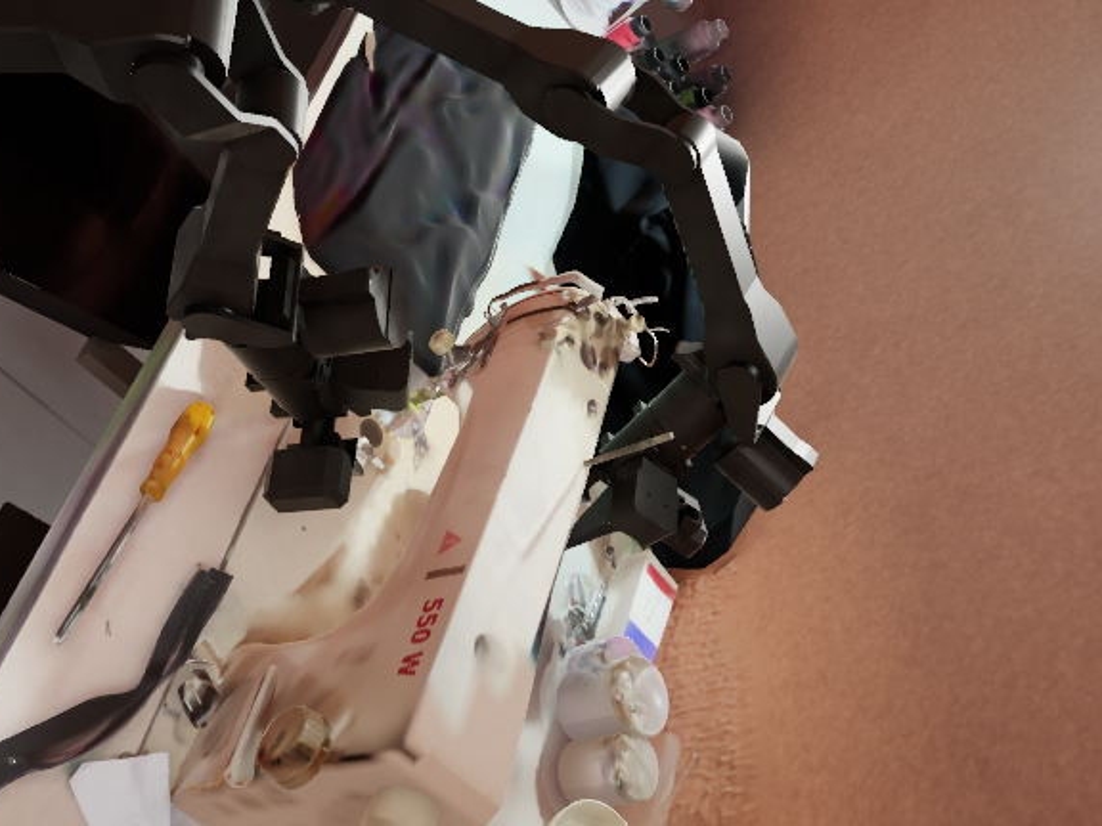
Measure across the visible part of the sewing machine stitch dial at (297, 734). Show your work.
True size ~ 4.7 cm
Endpoints: (262, 770), (317, 715)
Size in pixels = sqrt((317 - 262)**2 + (770 - 715)**2) = 78 px
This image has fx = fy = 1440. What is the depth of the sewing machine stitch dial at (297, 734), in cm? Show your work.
Depth = focal length * true size / size in pixels = 1440 * 4.7 / 78 = 86.8 cm
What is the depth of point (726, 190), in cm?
108.1
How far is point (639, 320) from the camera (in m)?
1.088
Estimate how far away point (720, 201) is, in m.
1.071
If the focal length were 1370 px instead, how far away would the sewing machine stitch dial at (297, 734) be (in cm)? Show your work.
Depth = focal length * true size / size in pixels = 1370 * 4.7 / 78 = 82.6 cm
